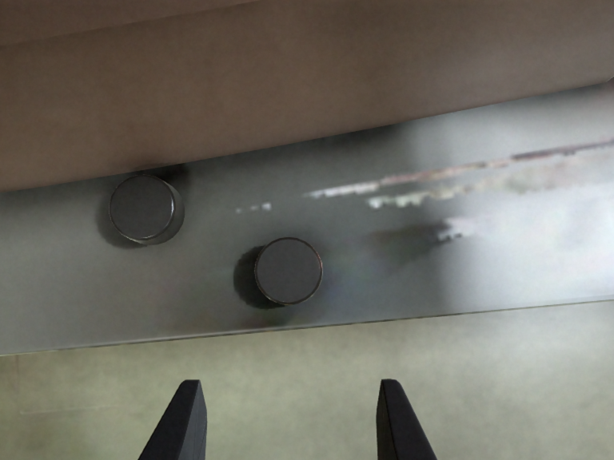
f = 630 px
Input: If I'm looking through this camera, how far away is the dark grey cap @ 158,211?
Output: approximately 15.6 centimetres
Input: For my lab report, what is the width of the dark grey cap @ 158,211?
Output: approximately 1.9 centimetres
